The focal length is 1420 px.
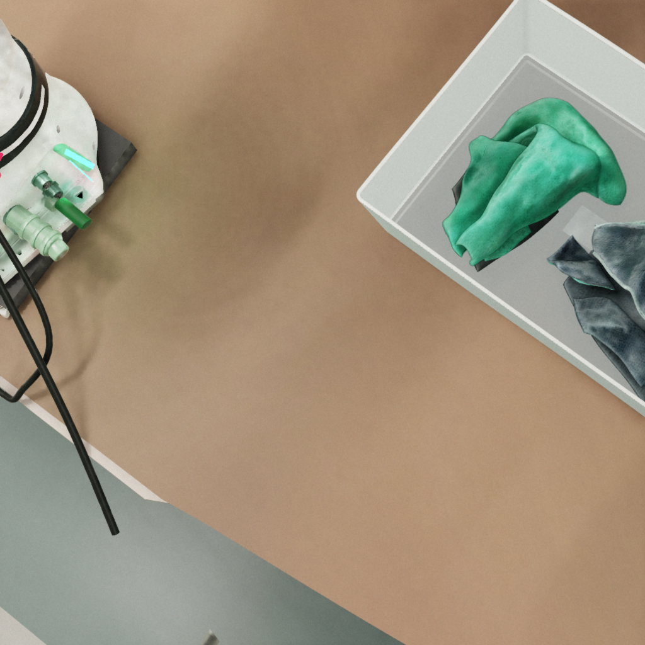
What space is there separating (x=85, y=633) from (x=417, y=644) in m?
0.897

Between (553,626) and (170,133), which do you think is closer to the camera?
(553,626)

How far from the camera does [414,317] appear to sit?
1294 mm

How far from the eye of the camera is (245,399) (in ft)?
4.257

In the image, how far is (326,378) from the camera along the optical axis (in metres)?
1.292

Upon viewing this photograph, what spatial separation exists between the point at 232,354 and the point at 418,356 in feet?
0.563

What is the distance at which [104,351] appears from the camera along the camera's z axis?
1.327 metres

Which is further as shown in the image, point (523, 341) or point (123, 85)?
point (123, 85)

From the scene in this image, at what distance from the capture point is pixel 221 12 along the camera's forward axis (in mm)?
1391

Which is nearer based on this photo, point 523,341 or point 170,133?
point 523,341

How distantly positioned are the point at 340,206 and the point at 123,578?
886 mm

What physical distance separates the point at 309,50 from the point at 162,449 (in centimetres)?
40.7

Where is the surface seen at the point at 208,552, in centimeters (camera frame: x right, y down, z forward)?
(-16.1, 32.5, 200.7)

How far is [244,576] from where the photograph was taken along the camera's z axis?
78.45 inches

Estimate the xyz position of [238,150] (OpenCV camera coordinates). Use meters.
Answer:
(-0.080, -0.164, 1.355)

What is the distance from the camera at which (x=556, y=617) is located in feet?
3.990

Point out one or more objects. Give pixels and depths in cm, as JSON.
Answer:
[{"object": "green cloth", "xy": [559, 154], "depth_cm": 123.8}]

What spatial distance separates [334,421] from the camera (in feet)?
4.205
